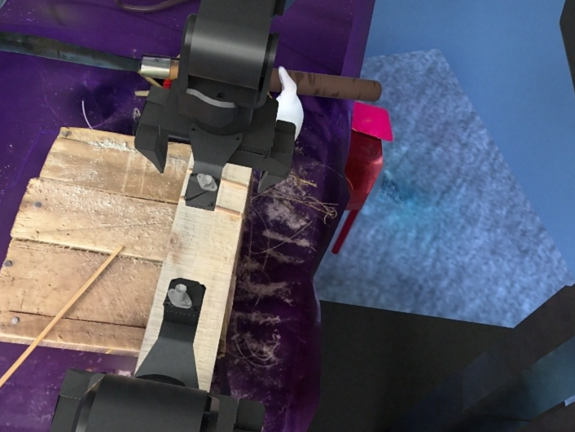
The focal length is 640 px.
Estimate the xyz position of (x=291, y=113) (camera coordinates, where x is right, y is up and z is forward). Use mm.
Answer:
(5, 131, 823)

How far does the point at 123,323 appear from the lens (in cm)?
63.2

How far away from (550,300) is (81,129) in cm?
52.3

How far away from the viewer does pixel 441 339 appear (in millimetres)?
1139

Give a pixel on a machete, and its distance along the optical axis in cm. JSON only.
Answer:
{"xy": [43, 48], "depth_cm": 82.0}

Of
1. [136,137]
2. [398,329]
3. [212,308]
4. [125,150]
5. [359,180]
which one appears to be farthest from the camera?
[359,180]

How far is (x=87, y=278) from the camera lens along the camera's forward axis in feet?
2.13

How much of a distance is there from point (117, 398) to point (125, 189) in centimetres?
39.2

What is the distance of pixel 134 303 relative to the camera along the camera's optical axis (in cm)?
64.4

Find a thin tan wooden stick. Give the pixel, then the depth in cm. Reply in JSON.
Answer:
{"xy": [23, 358], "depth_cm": 59.2}

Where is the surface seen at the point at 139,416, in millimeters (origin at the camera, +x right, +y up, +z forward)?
(-77, -104, 336)

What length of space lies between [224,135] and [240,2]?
0.389 ft

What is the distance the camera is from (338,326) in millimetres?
1119

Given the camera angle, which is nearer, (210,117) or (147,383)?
(147,383)

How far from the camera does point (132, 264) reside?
2.180ft

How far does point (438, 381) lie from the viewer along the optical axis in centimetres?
109.7

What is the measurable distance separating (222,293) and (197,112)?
19.5 cm

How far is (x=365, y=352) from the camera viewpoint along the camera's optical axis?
1.10 metres
